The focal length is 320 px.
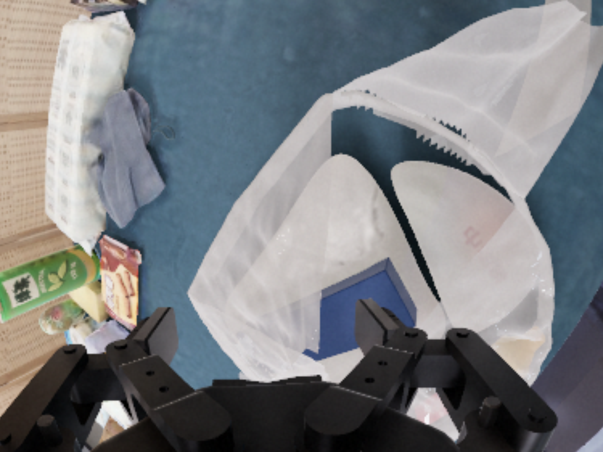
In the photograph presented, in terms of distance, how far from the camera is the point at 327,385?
7.9 cm

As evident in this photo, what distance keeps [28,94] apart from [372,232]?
1.163 metres

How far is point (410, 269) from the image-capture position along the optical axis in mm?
252

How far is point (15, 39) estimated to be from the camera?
1.869 ft

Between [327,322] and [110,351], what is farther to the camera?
[327,322]

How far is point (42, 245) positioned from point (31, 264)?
0.953m

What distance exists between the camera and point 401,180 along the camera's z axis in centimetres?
21.5

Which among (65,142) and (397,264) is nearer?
(397,264)

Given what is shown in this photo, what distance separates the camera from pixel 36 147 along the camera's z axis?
2.853 feet

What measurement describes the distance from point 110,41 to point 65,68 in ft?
0.289

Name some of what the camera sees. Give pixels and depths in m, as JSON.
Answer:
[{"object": "grey-blue cloth", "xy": [126, 118], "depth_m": 0.339}, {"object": "brown snack package", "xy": [116, 304], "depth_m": 0.434}, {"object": "translucent plastic bag", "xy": [262, 253], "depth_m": 0.221}]

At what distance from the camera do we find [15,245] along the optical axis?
36.39 inches

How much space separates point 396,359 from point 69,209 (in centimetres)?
46.4

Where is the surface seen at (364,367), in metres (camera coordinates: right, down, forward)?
(0.017, 0.037, 0.077)

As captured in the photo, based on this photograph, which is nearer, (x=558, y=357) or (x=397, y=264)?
(x=397, y=264)

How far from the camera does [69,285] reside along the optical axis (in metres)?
0.404

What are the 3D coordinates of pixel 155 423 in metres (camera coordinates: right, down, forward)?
(-0.032, 0.045, 0.058)

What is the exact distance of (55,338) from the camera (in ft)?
2.845
